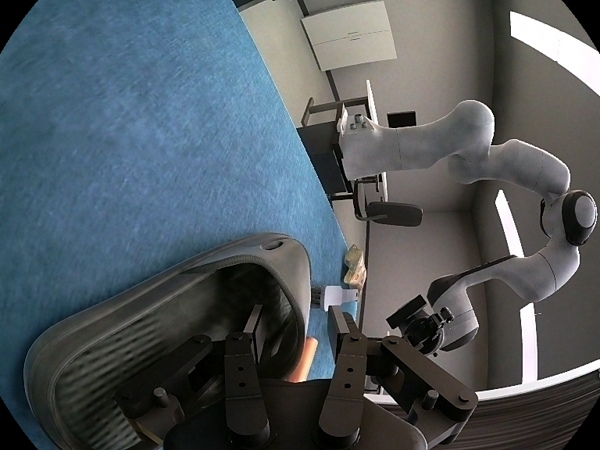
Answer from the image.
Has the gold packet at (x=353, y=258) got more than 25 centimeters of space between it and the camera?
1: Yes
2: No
1

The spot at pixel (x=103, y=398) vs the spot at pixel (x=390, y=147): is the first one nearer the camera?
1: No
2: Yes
2

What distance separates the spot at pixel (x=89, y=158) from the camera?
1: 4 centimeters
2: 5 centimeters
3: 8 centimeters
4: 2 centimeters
3

